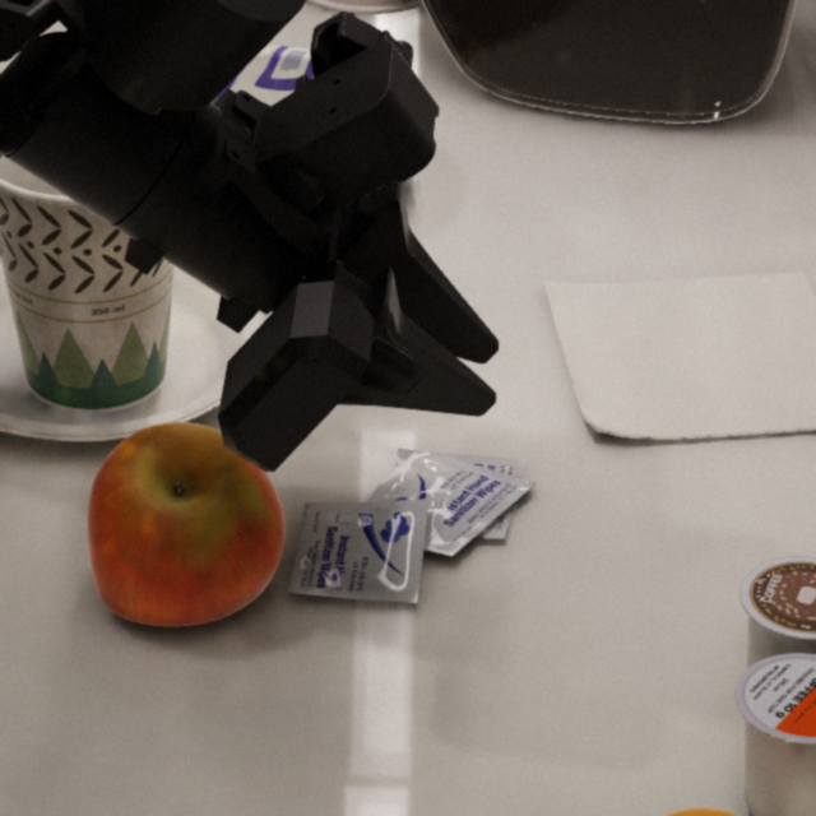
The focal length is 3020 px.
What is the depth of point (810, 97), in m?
1.509
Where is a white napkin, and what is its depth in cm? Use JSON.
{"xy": [627, 330], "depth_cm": 132.9}
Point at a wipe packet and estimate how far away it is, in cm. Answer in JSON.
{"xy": [441, 478], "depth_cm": 122.8}
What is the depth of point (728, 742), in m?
1.105
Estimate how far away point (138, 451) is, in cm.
114.2
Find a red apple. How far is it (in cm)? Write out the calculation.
Pixel: (149, 518)
Edge pixels: (186, 422), (186, 626)
Size in the image = 626 − 422 = 204 px
Physical size ≈ 7.8 cm
Distance = focal length × physical size / size in the image = 3020 × 7.8 / 204 = 115.5 cm
